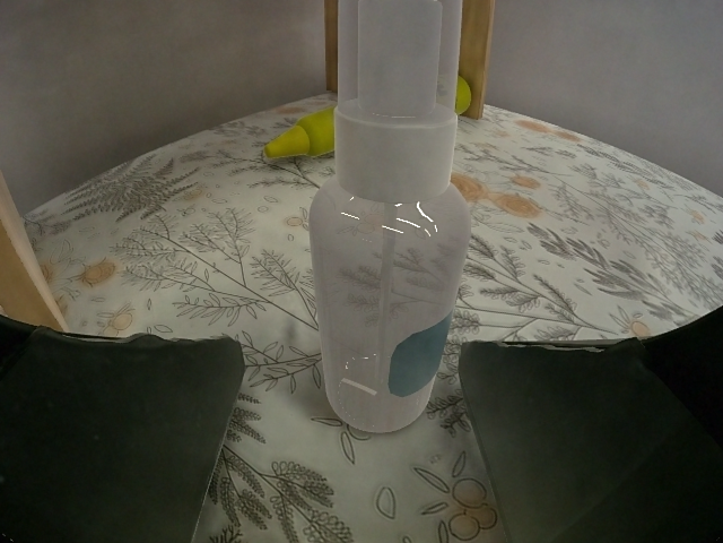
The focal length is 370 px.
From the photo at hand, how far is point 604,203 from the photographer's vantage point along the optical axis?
0.713 feet

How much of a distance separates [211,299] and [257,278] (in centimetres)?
2.1

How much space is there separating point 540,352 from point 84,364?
0.228ft

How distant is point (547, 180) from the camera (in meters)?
0.238

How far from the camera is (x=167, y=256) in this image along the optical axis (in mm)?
165

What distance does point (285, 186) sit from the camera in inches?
8.66

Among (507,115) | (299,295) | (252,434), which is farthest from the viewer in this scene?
(507,115)

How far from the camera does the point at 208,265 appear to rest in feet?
0.526

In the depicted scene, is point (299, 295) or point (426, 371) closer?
point (426, 371)

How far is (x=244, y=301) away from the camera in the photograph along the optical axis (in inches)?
5.62

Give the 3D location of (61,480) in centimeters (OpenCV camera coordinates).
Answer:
(-3.8, 2.6, 3.1)

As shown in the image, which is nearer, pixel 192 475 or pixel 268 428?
pixel 192 475

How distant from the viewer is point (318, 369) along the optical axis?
11.9cm

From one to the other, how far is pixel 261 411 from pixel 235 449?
0.049ft

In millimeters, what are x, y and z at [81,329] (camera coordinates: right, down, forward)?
(-120, 25, 126)

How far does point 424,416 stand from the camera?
0.345ft

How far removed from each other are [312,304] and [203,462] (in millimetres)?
78
